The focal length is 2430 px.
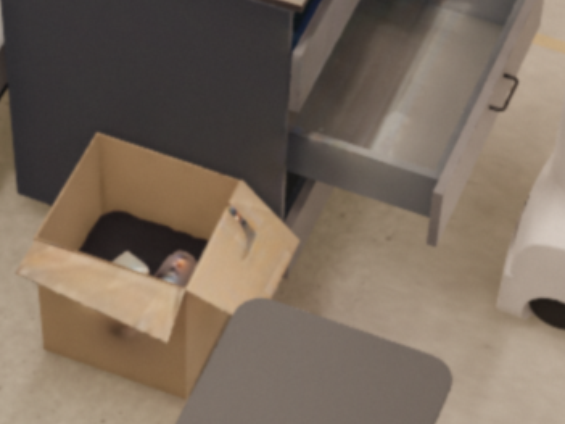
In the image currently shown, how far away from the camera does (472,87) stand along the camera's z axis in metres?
4.74

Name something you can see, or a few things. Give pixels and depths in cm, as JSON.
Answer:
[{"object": "wheeled table", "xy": [271, 400], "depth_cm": 392.5}, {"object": "cardboard box", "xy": [245, 232], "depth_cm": 456.2}]

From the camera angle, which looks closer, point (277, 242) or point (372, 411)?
point (372, 411)

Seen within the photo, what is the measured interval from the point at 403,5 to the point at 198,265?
0.77 metres

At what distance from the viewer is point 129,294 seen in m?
4.44

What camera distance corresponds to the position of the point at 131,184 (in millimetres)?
4734

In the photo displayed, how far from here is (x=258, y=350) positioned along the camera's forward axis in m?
3.99

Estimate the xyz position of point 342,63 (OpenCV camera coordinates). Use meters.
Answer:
(0.117, -0.291, 4.771)

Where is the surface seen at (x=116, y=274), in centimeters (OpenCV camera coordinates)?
(-30.4, 11.6, 445.2)

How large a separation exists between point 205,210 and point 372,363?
2.693 ft

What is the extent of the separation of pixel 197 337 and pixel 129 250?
0.23 meters

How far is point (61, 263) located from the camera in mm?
4472

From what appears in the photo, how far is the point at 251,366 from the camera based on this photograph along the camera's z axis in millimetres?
3965

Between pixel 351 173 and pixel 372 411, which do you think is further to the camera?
pixel 351 173

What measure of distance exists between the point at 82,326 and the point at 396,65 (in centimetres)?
80.0

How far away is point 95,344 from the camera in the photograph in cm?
468.0

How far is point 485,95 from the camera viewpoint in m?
4.57
